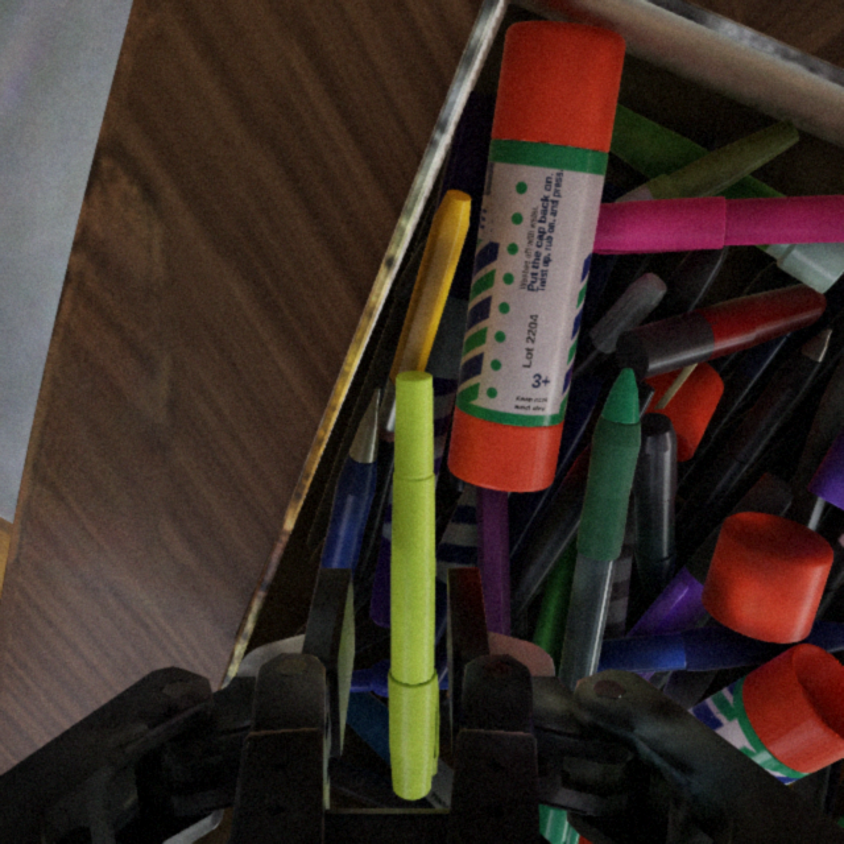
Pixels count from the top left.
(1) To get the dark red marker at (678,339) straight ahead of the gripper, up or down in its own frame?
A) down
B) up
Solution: B) up
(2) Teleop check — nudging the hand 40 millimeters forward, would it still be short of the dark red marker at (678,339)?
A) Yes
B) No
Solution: B) No
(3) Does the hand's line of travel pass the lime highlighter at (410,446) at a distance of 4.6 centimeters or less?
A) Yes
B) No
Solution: A) Yes
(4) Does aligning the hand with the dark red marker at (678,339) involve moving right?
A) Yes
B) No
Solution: A) Yes
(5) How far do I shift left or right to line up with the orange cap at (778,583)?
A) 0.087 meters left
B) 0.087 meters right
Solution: B) 0.087 meters right
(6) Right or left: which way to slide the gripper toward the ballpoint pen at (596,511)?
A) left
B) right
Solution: B) right
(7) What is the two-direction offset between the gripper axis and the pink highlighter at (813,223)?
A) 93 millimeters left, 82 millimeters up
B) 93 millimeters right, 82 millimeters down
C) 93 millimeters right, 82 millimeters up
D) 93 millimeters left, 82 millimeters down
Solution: C) 93 millimeters right, 82 millimeters up
